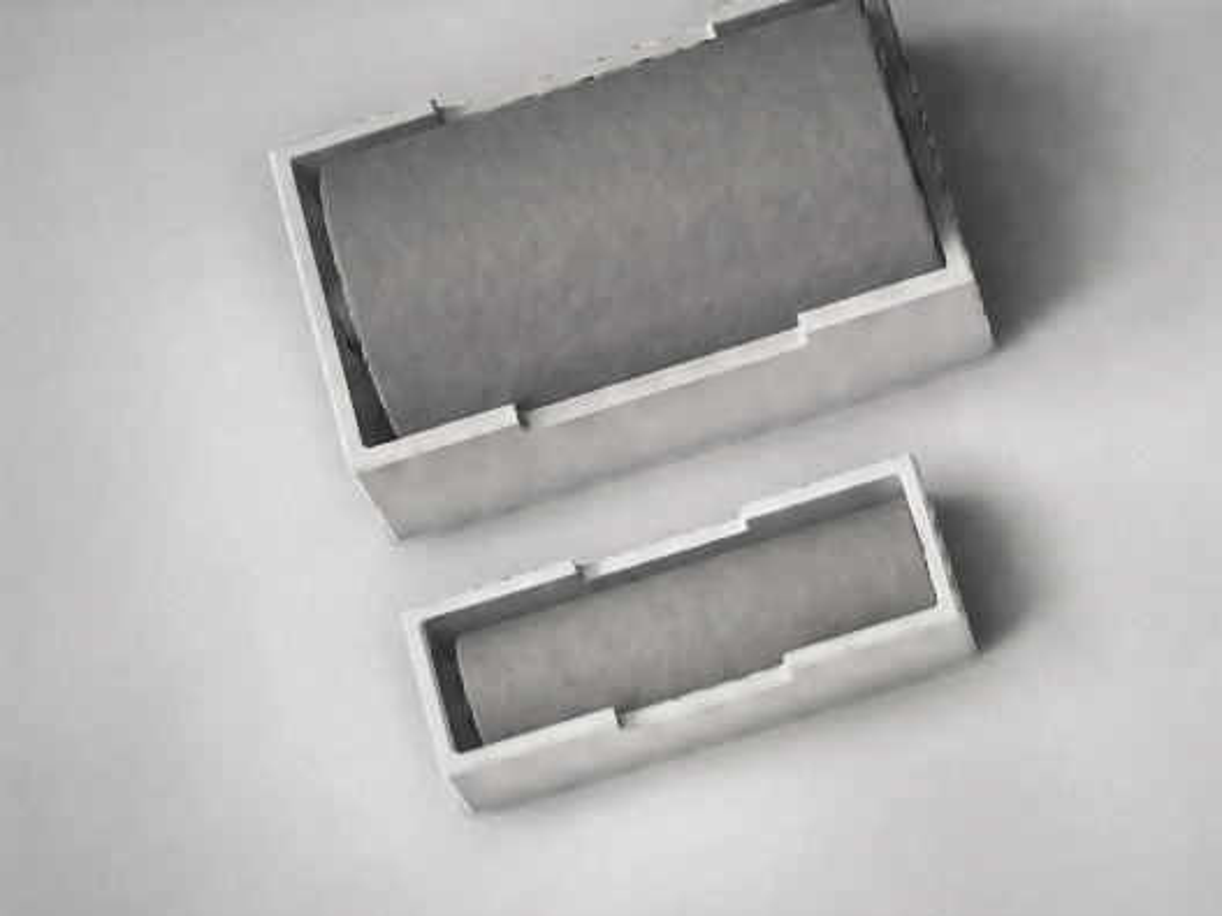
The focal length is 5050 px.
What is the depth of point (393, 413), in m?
0.514
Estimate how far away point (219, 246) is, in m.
0.550
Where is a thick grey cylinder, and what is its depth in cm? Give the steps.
Location: (717, 221)
Edge pixels: (336, 316), (906, 136)
Apparent size = √((906 − 336)² + (316 − 136)²) = 598 px
Physical size ≈ 6.0 cm
Depth = focal length × physical size / apparent size = 5050 × 6.0 / 598 = 50.7 cm
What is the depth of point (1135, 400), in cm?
52.7
